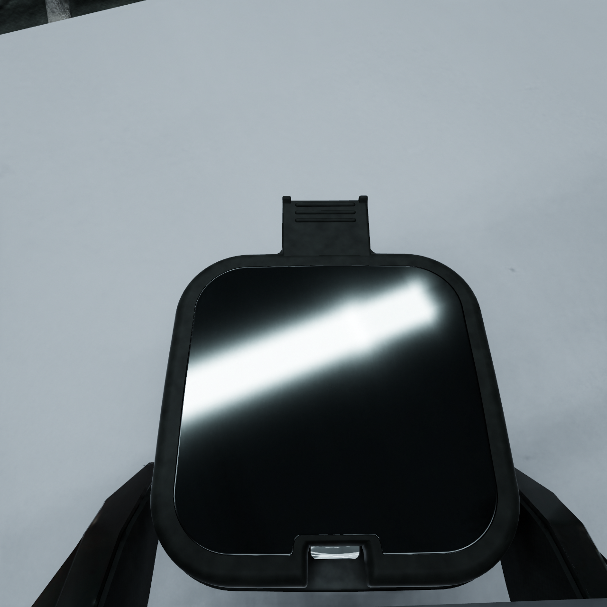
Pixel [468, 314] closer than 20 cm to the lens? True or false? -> true
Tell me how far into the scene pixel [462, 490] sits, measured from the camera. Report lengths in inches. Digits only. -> 3.8
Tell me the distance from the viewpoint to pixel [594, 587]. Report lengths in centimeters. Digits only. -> 8.6
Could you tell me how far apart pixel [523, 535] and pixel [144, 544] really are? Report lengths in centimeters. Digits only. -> 8.2
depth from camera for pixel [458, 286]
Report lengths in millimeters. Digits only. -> 119
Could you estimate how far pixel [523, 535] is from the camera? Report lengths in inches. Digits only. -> 4.1
